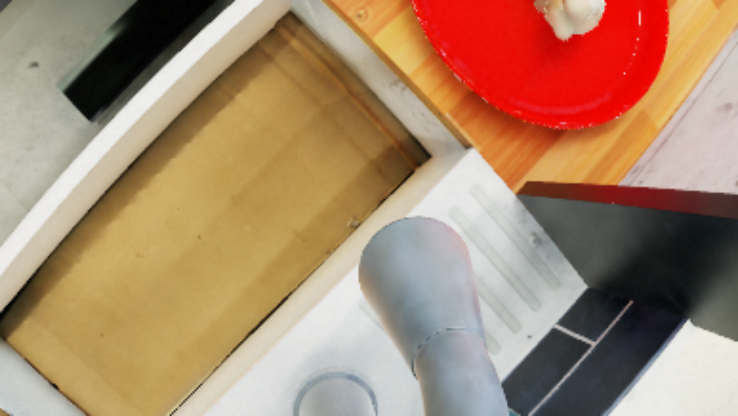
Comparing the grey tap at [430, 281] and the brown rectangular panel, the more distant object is the brown rectangular panel.
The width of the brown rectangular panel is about 0.149 meters.
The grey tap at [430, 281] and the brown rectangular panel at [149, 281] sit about 0.284 meters from each other.
